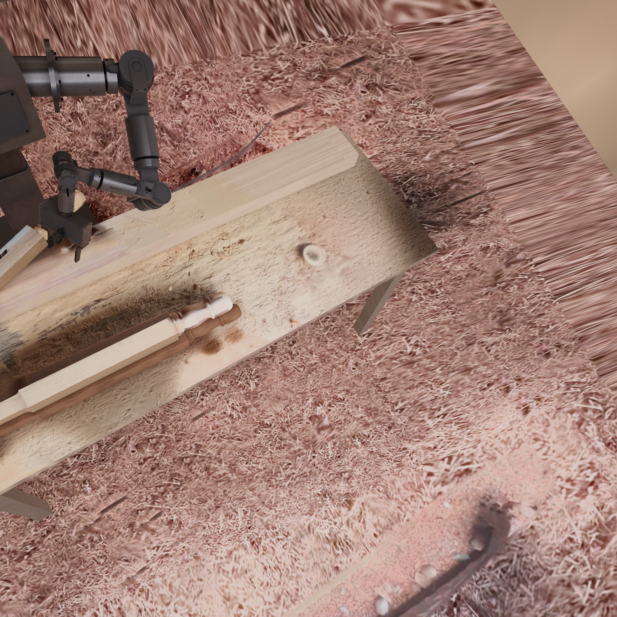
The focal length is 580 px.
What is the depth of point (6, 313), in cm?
201.2
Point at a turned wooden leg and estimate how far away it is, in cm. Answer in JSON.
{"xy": [231, 316], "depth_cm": 212.2}
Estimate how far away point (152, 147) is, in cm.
198.4
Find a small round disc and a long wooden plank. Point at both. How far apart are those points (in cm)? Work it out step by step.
Small round disc: pixel (301, 254), depth ≈ 233.4 cm
Long wooden plank: pixel (261, 189), depth ≈ 233.9 cm
Difference across the image ≈ 30.7 cm
Depth difference = 233.9 - 233.4 = 0.5 cm
Straight-line distance = √(difference across the image² + depth difference²) = √(30.7² + 0.5²) = 30.7 cm
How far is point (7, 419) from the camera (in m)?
1.828
